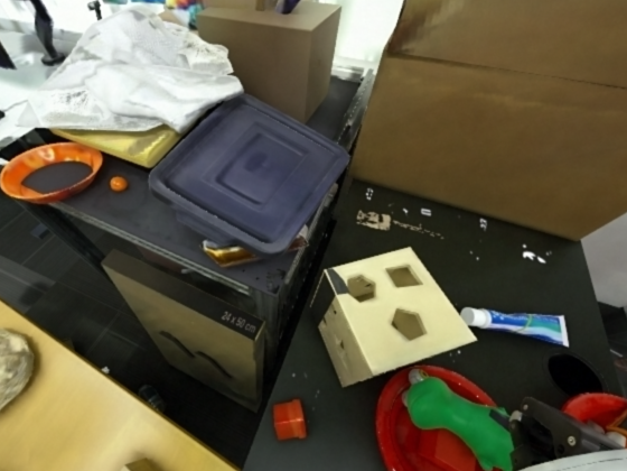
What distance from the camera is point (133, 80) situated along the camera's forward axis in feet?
1.402

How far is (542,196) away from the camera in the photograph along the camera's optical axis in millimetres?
614

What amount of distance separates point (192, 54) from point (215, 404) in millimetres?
1127

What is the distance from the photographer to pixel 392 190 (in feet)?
2.288

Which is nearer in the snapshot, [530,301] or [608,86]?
[608,86]

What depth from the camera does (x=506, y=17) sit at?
432 mm

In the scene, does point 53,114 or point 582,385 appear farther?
point 582,385

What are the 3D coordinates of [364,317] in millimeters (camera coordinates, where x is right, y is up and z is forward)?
(54, -107, 324)

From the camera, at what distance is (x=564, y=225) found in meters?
0.648

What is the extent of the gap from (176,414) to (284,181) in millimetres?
1014

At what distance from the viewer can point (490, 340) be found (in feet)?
1.603

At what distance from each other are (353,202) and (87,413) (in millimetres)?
640

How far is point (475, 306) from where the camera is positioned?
0.526 m

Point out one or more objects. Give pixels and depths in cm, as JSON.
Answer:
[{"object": "wooden shape sorter box", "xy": [400, 330], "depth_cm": 45.5}, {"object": "dark blue plastic lid", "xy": [248, 164], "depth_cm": 46.8}, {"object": "flat cardboard box", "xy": [205, 353], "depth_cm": 65.1}]

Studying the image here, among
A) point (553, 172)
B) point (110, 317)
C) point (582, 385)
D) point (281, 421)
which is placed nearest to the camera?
point (281, 421)

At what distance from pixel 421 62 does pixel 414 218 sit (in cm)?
29.8

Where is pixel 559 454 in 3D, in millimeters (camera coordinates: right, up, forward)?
(148, -140, 179)

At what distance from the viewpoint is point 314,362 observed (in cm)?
40.6
